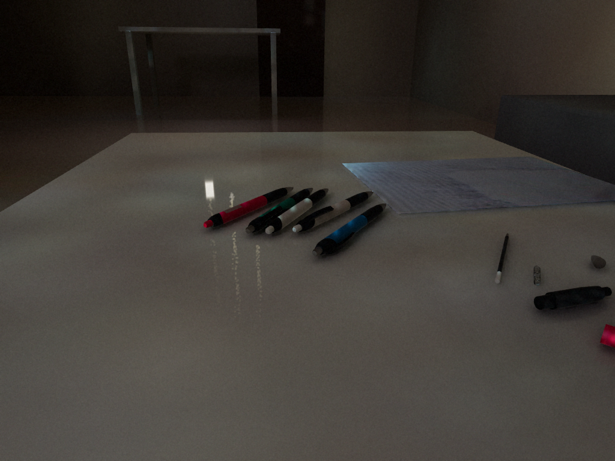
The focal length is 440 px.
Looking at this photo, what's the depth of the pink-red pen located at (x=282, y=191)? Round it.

19 inches

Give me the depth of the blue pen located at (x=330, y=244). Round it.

14 inches

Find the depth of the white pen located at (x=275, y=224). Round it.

15 inches

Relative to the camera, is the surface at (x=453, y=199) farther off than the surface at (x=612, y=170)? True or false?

False

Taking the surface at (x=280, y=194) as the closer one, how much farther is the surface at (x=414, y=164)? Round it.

6 inches

